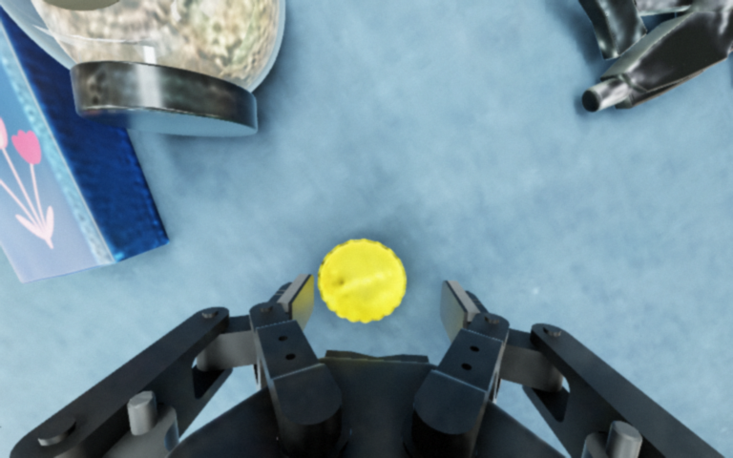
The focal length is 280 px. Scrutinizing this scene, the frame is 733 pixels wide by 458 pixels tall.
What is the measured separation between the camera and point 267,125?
0.512 ft

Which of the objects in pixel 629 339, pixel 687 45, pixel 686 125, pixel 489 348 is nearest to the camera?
pixel 489 348

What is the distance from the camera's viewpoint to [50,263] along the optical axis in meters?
0.138

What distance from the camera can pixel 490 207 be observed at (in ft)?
0.529

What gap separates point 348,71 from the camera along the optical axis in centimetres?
14.8

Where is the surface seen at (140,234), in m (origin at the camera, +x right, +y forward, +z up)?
(-0.124, 0.154, -0.003)

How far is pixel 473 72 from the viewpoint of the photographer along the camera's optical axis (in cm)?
14.6

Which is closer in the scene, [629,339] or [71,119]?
[71,119]

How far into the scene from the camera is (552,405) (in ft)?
0.295

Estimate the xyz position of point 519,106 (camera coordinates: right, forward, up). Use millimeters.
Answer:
(82, 149, 65)

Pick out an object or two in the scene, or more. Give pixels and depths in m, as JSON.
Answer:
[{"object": "yellow scalloped disc", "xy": [359, 294], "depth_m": 0.170}]

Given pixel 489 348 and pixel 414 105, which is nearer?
pixel 489 348

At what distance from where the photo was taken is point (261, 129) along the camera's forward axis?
157 mm

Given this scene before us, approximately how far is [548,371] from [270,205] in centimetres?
15.1

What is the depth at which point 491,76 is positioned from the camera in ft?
0.481

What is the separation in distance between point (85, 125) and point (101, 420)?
0.147m

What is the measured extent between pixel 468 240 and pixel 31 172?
22.0cm

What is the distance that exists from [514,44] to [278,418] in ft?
0.604
